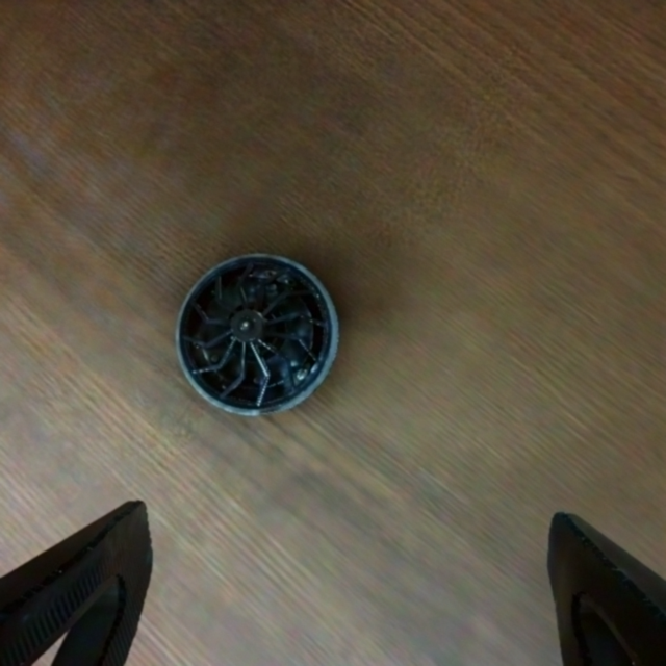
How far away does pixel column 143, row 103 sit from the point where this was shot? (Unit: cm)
18.4cm.
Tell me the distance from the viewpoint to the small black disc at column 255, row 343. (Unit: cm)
13.5cm.
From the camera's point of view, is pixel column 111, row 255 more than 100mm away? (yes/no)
Yes.
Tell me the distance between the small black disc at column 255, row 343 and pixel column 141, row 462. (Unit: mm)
69mm.
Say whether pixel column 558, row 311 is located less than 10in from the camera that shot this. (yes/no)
Yes.
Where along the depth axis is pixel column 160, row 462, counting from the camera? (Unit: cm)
16.4cm.
